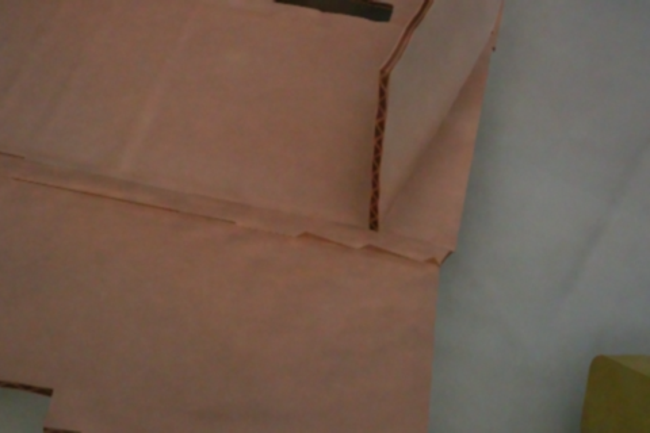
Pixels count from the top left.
The off-center distance of the spot at pixel x=559, y=294 from the gripper centerline is 1.9 inches to the right.
Weighing the spot at pixel x=523, y=145 against the spot at pixel x=605, y=22, the one closer to the hand is the spot at pixel x=523, y=145.
Measured along the approach axis, the fingertips are short of the spot at pixel x=559, y=294 by 0.8 inches.
